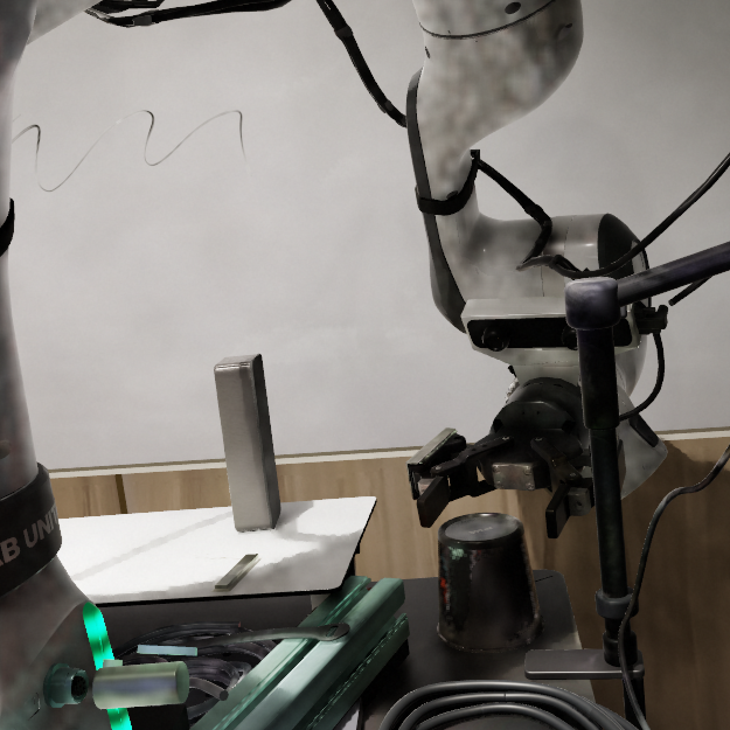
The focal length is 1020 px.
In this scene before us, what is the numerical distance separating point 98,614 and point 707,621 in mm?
843

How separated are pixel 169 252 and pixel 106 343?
127mm

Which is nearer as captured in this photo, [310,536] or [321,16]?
[310,536]

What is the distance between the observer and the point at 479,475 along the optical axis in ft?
3.630

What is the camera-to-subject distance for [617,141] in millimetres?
1013

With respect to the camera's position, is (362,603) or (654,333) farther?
(654,333)

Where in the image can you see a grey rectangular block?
[256, 449]

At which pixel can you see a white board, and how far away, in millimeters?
(172, 565), 702 millimeters

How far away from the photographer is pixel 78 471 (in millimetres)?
1168

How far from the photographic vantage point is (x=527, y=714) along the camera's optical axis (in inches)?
22.34

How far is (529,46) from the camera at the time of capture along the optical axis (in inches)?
26.56

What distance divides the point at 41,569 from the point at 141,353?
0.719 meters

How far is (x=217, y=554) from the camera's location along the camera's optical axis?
0.716 m

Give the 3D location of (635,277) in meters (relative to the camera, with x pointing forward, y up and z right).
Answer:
(0.557, 0.048, 0.148)

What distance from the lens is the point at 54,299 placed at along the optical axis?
3.696 feet

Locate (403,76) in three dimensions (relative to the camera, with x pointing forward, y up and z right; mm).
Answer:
(1026, 290, 39)

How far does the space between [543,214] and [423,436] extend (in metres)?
0.338

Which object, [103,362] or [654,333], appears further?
[103,362]

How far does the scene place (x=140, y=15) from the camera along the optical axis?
1.747 feet

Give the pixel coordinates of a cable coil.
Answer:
[439, 696]

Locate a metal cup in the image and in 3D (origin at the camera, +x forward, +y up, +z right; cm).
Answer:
(474, 617), at (64.9, -16.0, 7.0)
